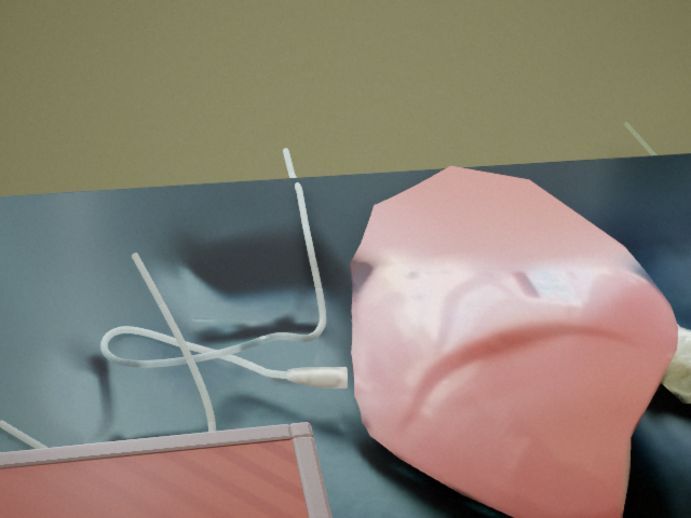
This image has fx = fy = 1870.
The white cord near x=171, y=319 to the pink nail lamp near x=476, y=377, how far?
16.8cm
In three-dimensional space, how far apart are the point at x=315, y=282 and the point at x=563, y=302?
15.4cm
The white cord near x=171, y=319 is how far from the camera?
96.7cm
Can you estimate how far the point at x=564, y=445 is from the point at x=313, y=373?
14.6cm
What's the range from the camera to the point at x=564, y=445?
88.8cm
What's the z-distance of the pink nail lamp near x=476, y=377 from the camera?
90.6cm
